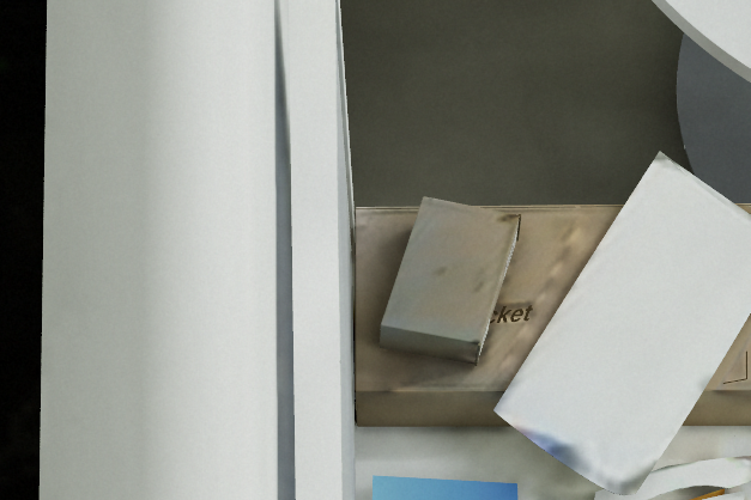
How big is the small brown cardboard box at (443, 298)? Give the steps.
Real size ≈ 13.7 cm
Edges: (425, 355), (474, 207)
Size in pixels = √((474 - 425)² + (355 - 207)²) = 156 px
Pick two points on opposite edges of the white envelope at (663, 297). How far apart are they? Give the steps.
Real size ≈ 28.6 cm
Edges: (559, 461), (727, 198)
Size in pixels = √((727 - 559)² + (461 - 198)²) = 312 px
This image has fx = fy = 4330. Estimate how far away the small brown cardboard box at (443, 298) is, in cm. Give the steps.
Depth = focal length × real size / size in pixels = 4330 × 13.7 / 156 = 380.3 cm
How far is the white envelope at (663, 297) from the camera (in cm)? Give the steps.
Depth = focal length × real size / size in pixels = 4330 × 28.6 / 312 = 396.9 cm
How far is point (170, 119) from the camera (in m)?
2.01
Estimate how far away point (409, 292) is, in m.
3.76
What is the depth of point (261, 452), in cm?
299.0
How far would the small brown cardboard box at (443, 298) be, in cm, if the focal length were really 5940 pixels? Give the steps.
Depth = focal length × real size / size in pixels = 5940 × 13.7 / 156 = 521.7 cm
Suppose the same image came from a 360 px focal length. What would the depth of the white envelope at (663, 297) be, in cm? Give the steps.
Depth = focal length × real size / size in pixels = 360 × 28.6 / 312 = 33.0 cm
